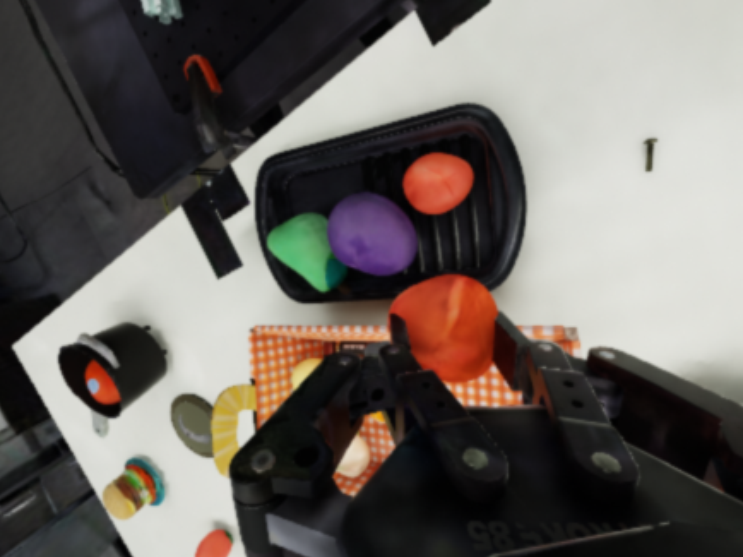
[request] Say whether the green pear at (315,252) is less than 8 in from the pincer tips. Reply YES or NO.
[reply] YES.
[request] quick check: the purple fruit at (375,223) left or right of the tool tip
[reply] Left.
[request] What's the depth of the purple fruit at (375,223) in this frame? (in inches) Round it.
[reply] ~10 in.
